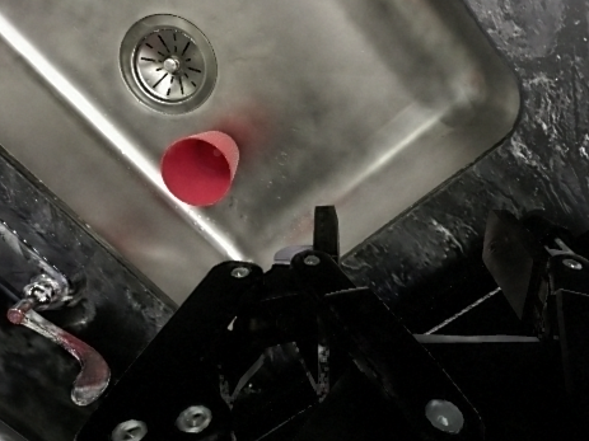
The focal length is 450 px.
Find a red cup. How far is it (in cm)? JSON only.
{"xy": [183, 164], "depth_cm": 52.9}
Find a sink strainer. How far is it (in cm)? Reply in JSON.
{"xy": [163, 59], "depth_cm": 54.8}
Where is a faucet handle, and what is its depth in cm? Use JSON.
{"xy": [80, 390], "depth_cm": 37.1}
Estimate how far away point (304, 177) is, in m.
0.565
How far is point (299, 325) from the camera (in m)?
0.120
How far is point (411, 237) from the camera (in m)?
0.428
